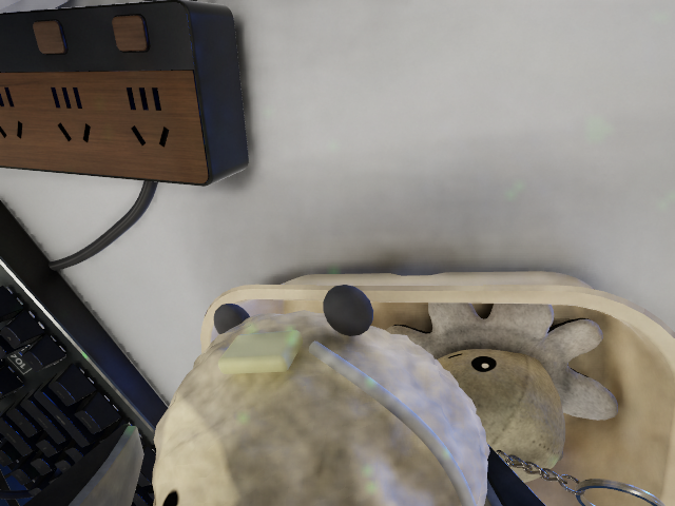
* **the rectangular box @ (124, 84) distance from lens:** 7.1 in.
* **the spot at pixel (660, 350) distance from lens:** 5.3 in.
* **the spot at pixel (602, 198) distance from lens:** 6.7 in.
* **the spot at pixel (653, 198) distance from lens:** 6.4 in.
